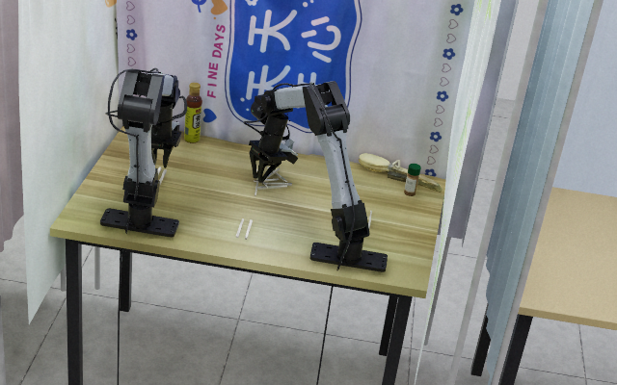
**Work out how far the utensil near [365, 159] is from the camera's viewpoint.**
Approximately 3.22 metres

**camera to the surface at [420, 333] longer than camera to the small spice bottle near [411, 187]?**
Yes

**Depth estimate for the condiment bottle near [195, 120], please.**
Approximately 3.21 metres

